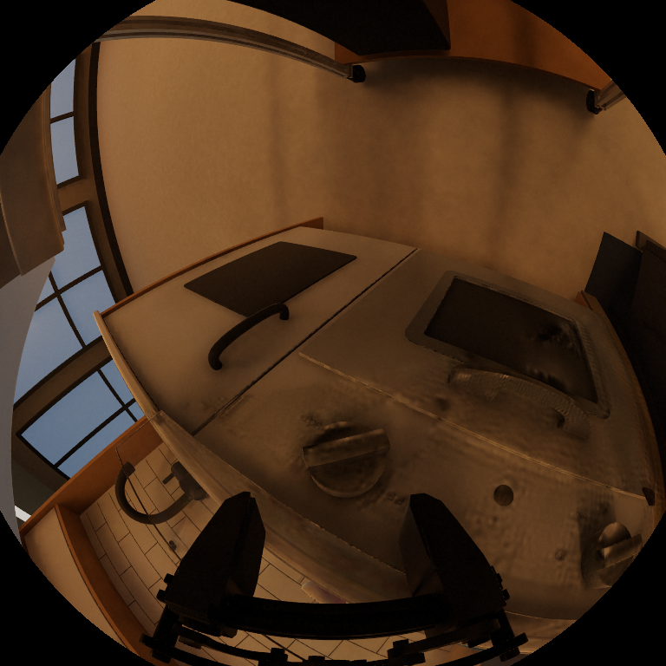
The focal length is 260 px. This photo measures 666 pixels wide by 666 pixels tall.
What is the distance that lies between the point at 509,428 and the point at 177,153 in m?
1.29

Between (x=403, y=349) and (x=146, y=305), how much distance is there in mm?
310

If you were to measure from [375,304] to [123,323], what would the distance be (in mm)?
297

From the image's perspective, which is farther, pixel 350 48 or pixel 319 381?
pixel 350 48

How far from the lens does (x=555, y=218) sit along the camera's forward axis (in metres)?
0.31

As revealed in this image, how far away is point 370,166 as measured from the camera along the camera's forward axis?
1.510 feet

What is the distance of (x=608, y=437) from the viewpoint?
0.11 m

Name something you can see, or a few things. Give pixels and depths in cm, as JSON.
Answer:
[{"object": "oven door", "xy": [408, 348], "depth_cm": 20.3}, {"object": "oven knob", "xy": [338, 469], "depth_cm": 11.4}]

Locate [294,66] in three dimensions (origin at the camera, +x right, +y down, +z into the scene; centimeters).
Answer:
(-9.3, -64.0, 38.3)

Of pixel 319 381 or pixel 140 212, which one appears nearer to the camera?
pixel 319 381

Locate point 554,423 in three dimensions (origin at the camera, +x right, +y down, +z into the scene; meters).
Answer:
(0.160, 0.065, 0.131)

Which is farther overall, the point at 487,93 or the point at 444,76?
the point at 444,76

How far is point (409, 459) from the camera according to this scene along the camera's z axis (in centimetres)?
13.1

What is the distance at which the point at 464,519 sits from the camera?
0.320 ft

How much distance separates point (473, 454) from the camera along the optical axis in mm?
128

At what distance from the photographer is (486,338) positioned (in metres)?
0.21

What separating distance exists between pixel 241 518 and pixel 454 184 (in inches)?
20.92

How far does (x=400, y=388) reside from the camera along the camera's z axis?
0.555 feet
